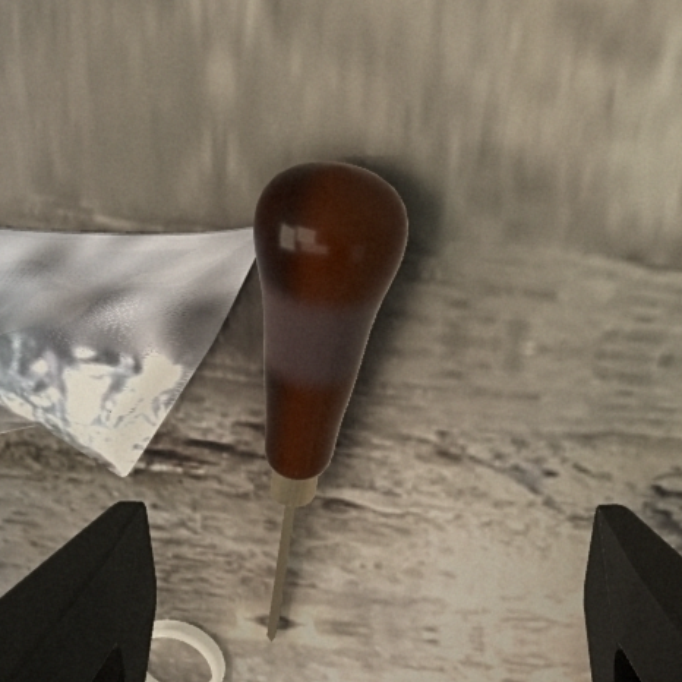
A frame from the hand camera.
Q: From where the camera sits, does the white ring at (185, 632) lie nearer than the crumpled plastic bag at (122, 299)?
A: no
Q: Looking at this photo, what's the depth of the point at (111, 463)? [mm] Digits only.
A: 206
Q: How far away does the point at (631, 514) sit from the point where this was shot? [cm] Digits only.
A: 11
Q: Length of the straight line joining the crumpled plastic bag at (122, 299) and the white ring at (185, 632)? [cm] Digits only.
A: 7
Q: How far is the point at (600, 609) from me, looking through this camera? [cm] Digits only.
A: 11
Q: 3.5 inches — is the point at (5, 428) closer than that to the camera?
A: no
